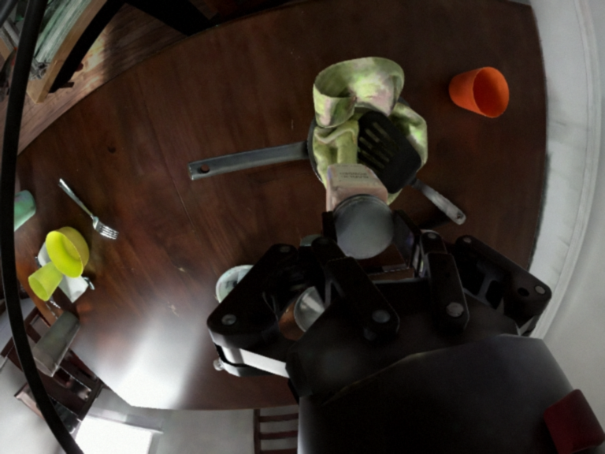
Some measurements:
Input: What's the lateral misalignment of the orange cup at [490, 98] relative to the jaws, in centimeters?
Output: 25.9 cm right
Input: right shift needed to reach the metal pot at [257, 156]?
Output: No
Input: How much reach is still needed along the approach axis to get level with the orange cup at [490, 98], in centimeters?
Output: About 22.7 cm
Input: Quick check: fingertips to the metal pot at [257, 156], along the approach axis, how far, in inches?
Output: About 6.5 in
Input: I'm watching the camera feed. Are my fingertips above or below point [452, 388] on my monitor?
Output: Above
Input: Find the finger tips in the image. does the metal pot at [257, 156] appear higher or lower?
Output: Higher
